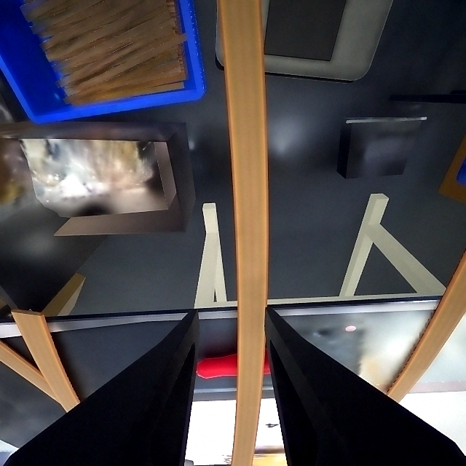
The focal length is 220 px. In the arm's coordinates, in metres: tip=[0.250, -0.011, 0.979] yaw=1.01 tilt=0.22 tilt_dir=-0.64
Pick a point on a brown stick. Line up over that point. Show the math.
Brown stick: pixel (250, 381)
Where the gripper would land: (231, 110)
Offset right in the picture ≈ 0.012 m
Offset up in the picture ≈ -0.073 m
Picture right, in the arm's axes = (cos(yaw), sin(yaw)) = (cos(1.01), sin(1.01)) = (0.532, 0.847)
Picture up, in the arm's axes = (-sin(yaw), cos(yaw)) = (-0.847, 0.532)
Move = offset right × picture right + offset up × picture up = 0.012 × (0.532, 0.847) + (-0.073) × (-0.847, 0.532) = (0.068, -0.029) m
Target = tip + move = (0.250, -0.011) + (0.068, -0.029) = (0.318, -0.040) m
Length of the move = √(0.068² + (-0.029)²) = 0.074 m
Already lined up (within 0.02 m)? 0.074 ≥ 0.02, so no
